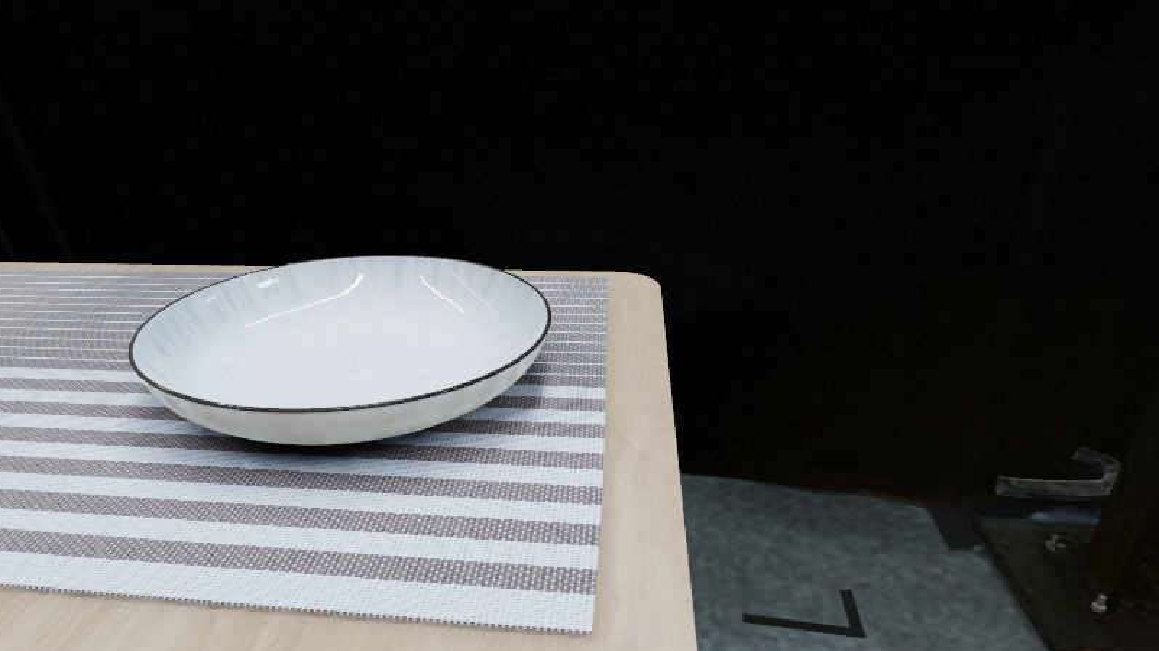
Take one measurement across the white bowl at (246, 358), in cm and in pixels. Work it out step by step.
Real size ≈ 17.5 cm
Edges: (133, 369), (548, 331)
Size in pixels = sqrt((548 - 133)^2 + (369 - 331)^2) = 417 px
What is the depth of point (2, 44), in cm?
142.3
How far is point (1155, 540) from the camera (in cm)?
109.7
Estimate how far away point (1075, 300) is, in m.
1.206
